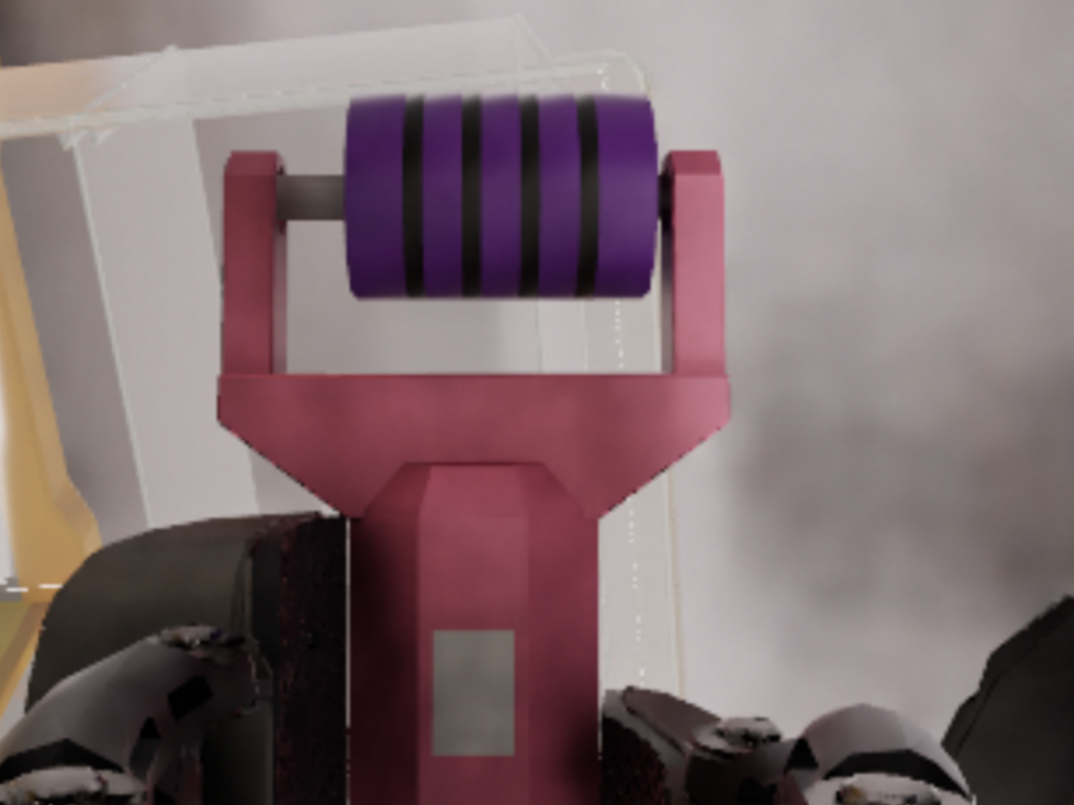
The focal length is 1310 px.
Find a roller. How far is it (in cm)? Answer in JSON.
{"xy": [550, 225], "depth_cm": 13.3}
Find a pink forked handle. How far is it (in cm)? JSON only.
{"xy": [495, 509], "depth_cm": 12.9}
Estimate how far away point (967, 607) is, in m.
0.320
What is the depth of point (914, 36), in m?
0.275
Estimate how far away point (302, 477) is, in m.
0.135
